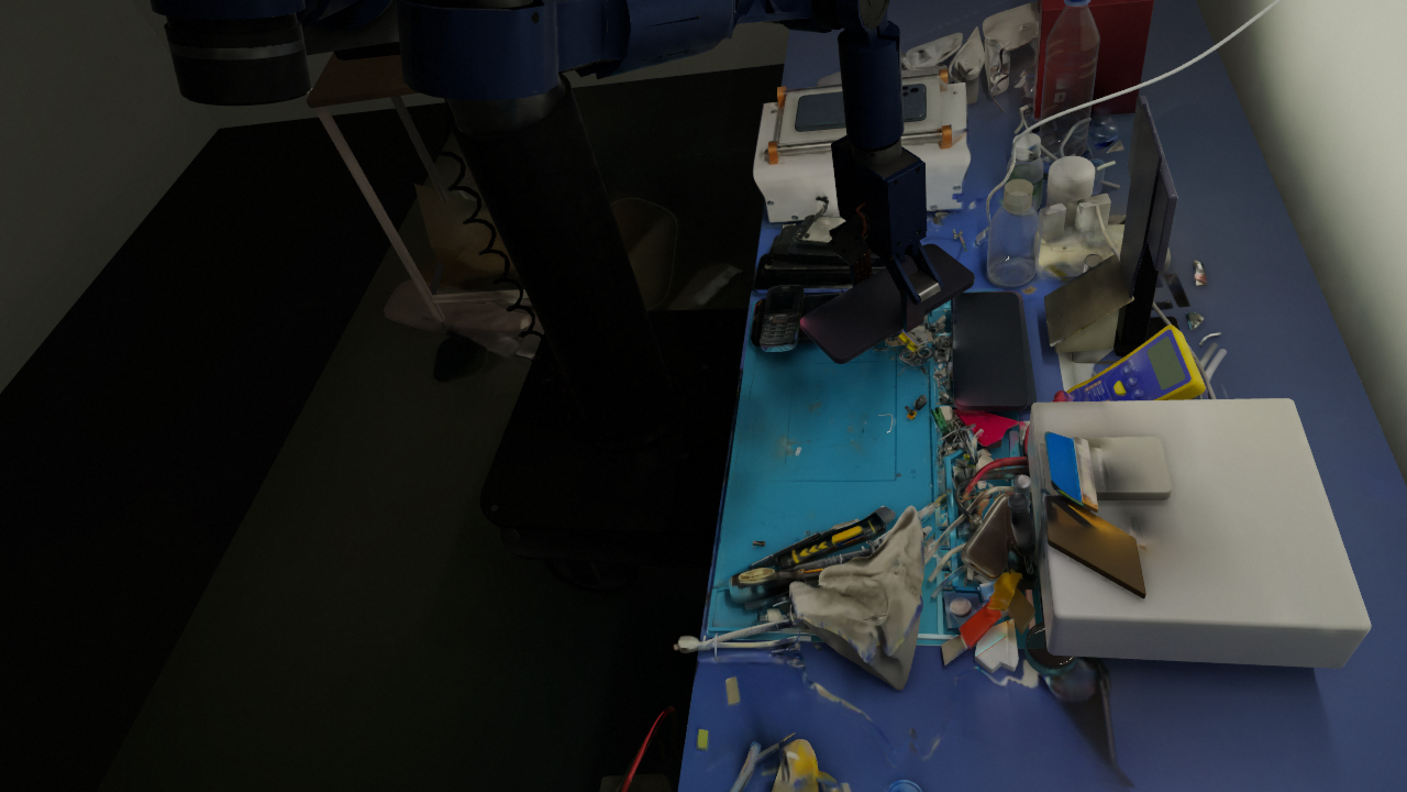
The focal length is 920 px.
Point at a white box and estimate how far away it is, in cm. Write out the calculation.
Position in the image: (1149, 471)
Opposite edges: (1196, 399), (1201, 662)
Apparent size = √((1201 - 1196)² + (662 - 399)²) = 263 px
Physical size ≈ 22.0 cm
Depth = focal length · physical size / apparent size = 920 · 22.0 / 263 = 77.0 cm
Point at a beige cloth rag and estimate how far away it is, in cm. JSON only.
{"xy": [873, 620], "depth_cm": 78.7}
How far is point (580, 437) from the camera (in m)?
1.56
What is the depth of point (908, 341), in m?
1.03
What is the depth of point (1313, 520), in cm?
69.2
